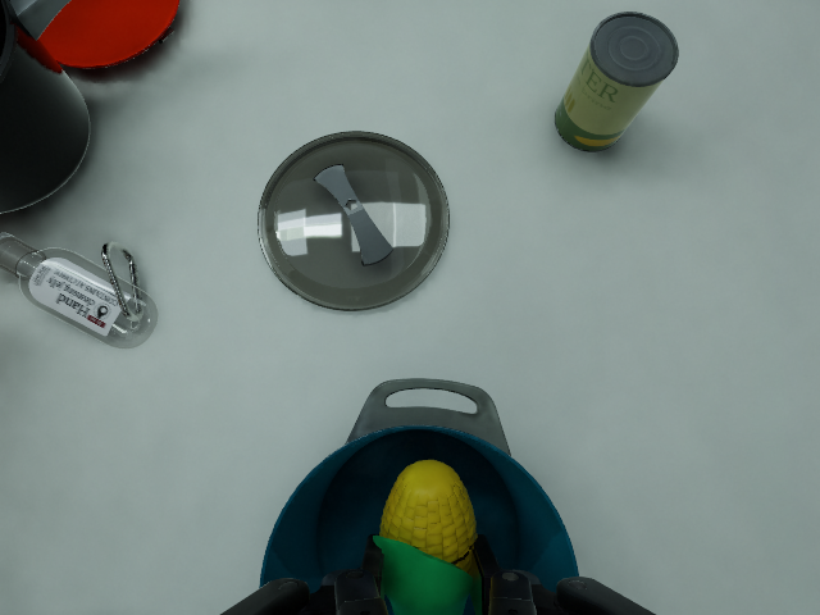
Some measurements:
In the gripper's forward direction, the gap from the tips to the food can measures 3.4 centimeters.
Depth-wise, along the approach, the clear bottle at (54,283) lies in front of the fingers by 5.3 centimeters.
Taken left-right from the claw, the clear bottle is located 19.7 centimeters to the left.
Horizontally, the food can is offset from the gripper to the right.
